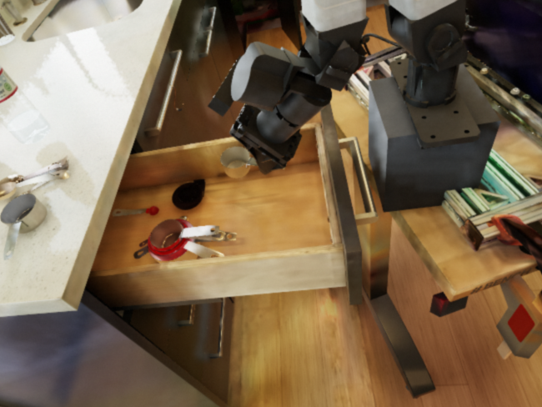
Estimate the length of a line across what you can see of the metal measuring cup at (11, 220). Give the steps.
Real size ≈ 5.0 cm
Edges: (1, 211), (25, 233)
Size in pixels = √((25 - 1)² + (233 - 211)²) = 33 px
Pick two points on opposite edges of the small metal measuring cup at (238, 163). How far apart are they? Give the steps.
Real size ≈ 5.8 cm
Edges: (230, 147), (244, 175)
Size in pixels = √((244 - 230)² + (175 - 147)²) = 31 px
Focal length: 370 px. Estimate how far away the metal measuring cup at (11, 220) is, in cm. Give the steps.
Depth = focal length × real size / size in pixels = 370 × 5.0 / 33 = 56.1 cm
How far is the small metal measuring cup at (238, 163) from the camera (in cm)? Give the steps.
Depth = focal length × real size / size in pixels = 370 × 5.8 / 31 = 69.2 cm
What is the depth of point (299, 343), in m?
1.256
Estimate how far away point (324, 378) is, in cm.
117.0
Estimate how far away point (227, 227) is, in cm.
66.6
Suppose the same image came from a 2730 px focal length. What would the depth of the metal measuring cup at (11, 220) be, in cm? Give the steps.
Depth = focal length × real size / size in pixels = 2730 × 5.0 / 33 = 413.6 cm
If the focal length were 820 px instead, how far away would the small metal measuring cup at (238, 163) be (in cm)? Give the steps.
Depth = focal length × real size / size in pixels = 820 × 5.8 / 31 = 153.4 cm
